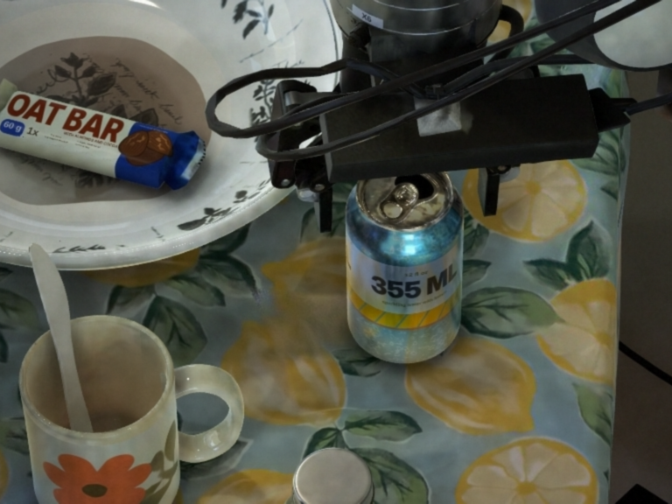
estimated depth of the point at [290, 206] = 1.70 metres
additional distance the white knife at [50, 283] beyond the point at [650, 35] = 0.22 metres
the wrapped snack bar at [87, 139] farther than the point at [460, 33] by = 0.30 metres
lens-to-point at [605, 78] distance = 1.78 metres
